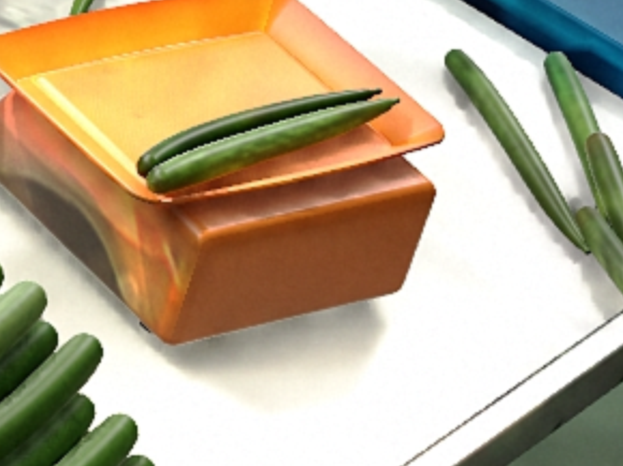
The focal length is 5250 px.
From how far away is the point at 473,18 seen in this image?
4183 millimetres

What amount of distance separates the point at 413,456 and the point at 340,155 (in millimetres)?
230

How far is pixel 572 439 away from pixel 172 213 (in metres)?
1.63

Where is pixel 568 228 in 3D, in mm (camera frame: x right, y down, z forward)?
(193, -3, 3944)

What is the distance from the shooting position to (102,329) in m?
3.68

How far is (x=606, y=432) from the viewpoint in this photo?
5230mm

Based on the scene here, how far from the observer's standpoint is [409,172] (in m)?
3.75

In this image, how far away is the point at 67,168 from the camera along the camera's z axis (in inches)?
145.73

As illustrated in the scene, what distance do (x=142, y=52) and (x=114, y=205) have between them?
16.9 cm

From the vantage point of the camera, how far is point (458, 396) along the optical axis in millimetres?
3743

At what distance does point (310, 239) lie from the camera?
144.97 inches

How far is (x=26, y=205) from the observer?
3.75 metres

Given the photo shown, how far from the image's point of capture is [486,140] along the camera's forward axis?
4037 mm

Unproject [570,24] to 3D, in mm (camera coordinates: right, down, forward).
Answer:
(205, -165, 4150)

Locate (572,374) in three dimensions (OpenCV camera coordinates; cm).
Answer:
(18.8, 10.2, 378.0)
